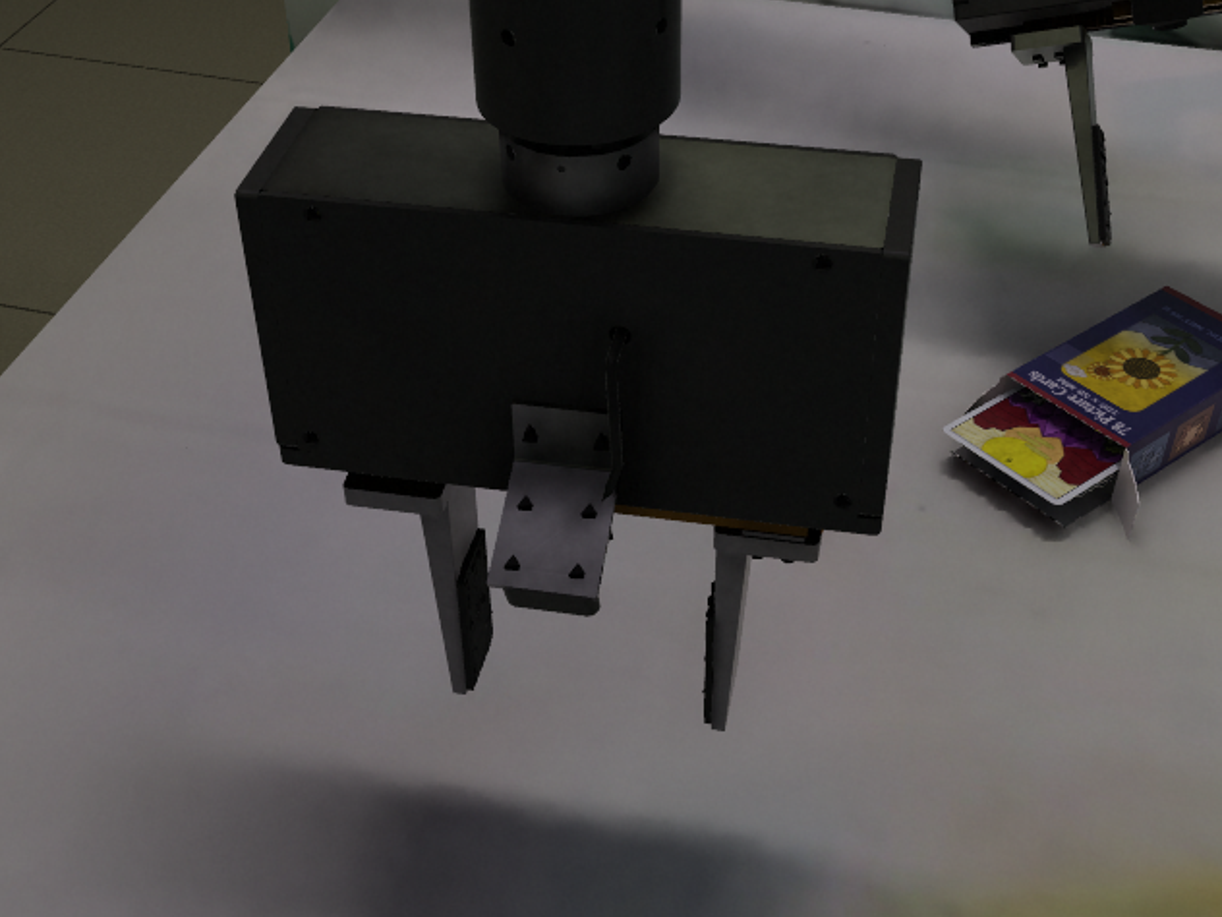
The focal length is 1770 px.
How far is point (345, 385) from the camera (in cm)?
44.2
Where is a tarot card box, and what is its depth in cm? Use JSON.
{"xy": [1145, 354], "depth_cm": 71.0}
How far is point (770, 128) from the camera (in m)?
0.915
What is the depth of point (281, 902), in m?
0.535
